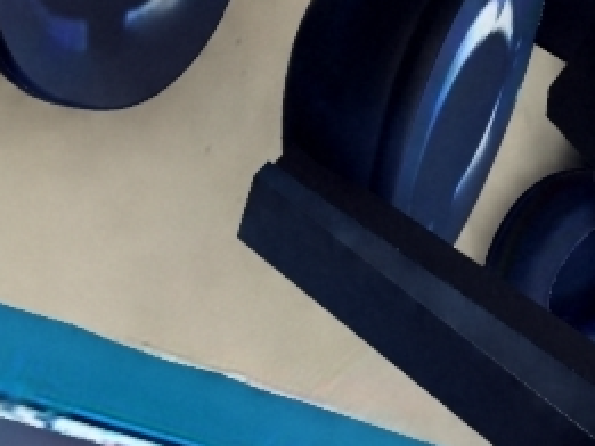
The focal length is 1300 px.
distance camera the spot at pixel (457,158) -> The depth is 270 millimeters.
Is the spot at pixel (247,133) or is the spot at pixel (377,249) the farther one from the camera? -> The spot at pixel (247,133) is further.
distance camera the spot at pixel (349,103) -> It's roughly 229 millimeters from the lens.
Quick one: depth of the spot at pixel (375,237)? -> The camera is 229 millimeters from the spot at pixel (375,237).
